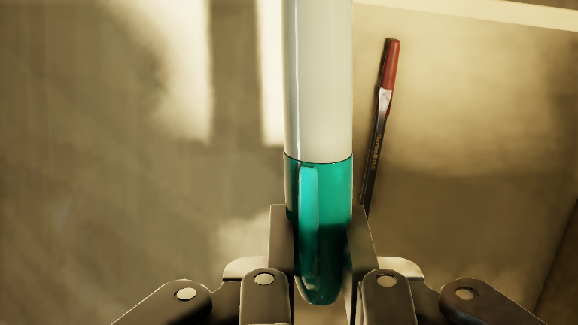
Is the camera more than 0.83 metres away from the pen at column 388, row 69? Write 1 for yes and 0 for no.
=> 0
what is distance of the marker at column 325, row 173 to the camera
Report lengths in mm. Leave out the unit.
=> 176
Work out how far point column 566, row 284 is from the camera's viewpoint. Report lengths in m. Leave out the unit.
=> 0.527
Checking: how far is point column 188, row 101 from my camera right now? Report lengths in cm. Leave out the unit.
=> 22.9
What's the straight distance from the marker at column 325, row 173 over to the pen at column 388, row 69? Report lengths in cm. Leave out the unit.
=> 28.7
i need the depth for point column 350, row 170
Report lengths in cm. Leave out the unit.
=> 17.9
